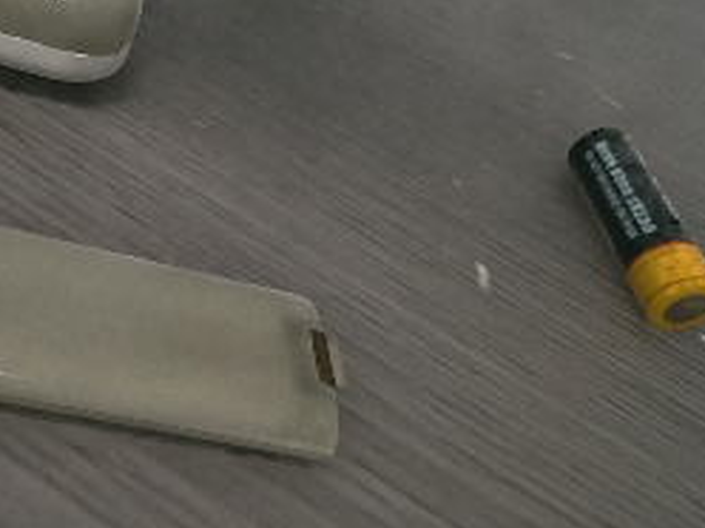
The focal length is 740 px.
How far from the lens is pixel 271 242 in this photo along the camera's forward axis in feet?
0.365

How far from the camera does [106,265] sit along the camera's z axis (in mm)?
81

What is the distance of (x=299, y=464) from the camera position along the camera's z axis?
85mm

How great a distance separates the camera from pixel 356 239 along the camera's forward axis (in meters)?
0.122

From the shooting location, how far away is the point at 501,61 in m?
0.203

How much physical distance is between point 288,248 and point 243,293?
0.076 ft

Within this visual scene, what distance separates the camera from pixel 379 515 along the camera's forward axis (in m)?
0.086

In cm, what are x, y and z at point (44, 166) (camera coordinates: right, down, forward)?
(-4.3, -1.4, 9.8)

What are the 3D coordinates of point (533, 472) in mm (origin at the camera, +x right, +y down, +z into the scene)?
(21, 28, 105)

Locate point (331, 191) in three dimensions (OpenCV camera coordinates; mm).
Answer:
(-5, -11, 129)

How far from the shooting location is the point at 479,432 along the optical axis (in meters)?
0.105

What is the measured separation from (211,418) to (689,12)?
10.68 inches

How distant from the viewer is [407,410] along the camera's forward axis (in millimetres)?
101

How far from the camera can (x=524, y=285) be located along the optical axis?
13.6cm
